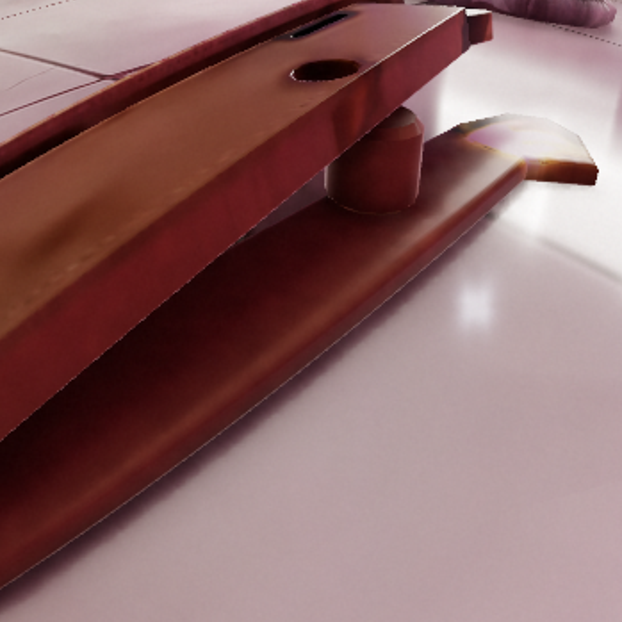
What's the depth of the spot at pixel (603,250) in this frame, in millimetres? Digits only.

136

What depth would a depth sensor at the camera report for the spot at pixel (168,610), in millimetres? Digits only.

66

Checking: how far is the spot at pixel (31,139) from my camera right now, in millimetres? Digits only.

106

is the spot at pixel (250,414) further away than 70mm from cam
Reply YES or NO.

YES

